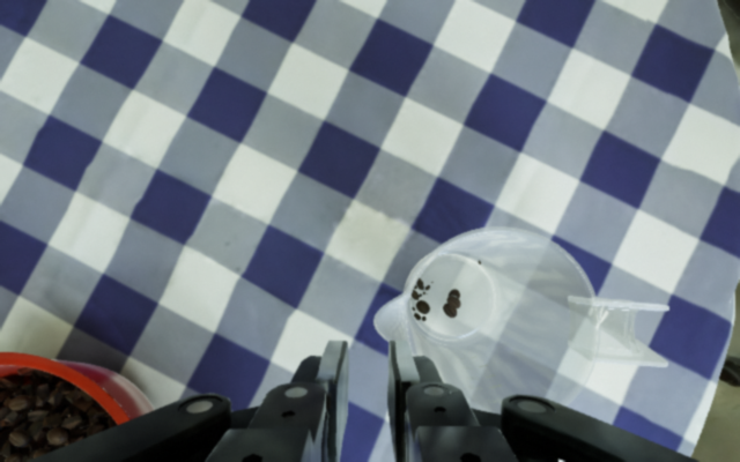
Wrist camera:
Exercise: find the lateral displacement from the fingertips to the red bowl @ x=126, y=405. Something like 13.2 centimetres left.
Am I closer to the spot at x=294, y=195 or to the spot at x=581, y=109? It would be the spot at x=294, y=195.
The spot at x=60, y=415, left or right of the fingertips, and how much? Best guess: 18.3 centimetres left.
How far forward is the red bowl @ x=126, y=405, measured from the fingertips along where the gripper points? Roughly 7.0 centimetres.
If I'm looking through this camera, how far away is the spot at x=60, y=415? The depth is 20.2 centimetres.
